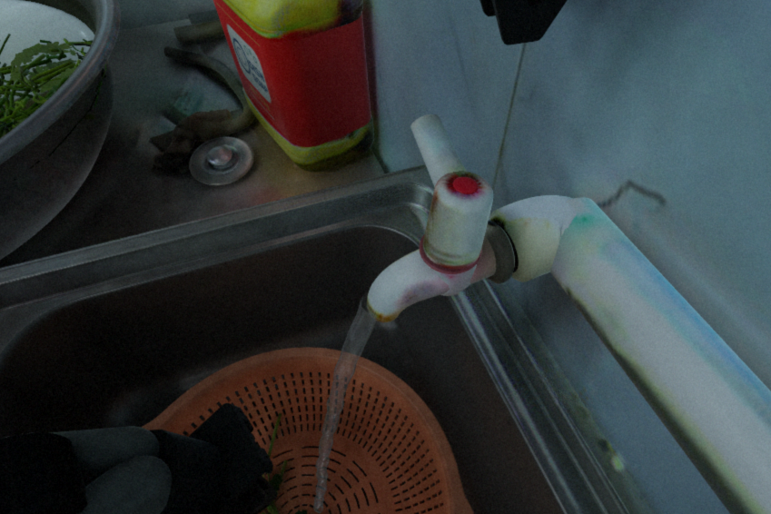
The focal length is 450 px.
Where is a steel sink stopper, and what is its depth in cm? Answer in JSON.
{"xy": [230, 153], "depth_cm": 61.1}
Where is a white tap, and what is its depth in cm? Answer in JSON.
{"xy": [458, 232], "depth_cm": 18.1}
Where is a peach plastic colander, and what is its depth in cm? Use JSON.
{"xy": [271, 364], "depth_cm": 44.4}
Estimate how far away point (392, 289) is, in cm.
20.5
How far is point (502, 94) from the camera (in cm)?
29.7
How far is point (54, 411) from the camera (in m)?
0.402
